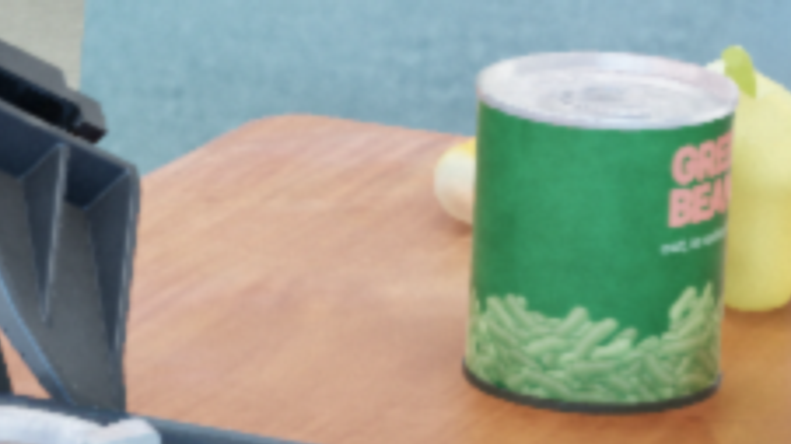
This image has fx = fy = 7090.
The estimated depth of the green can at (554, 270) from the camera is 1.8 m.
